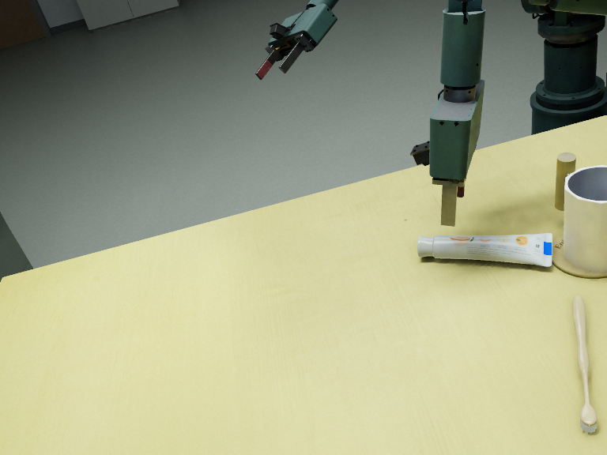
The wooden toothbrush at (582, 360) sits 647 millimetres from the camera.
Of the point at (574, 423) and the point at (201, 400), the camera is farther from the point at (201, 400).
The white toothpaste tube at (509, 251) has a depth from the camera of 798 millimetres.
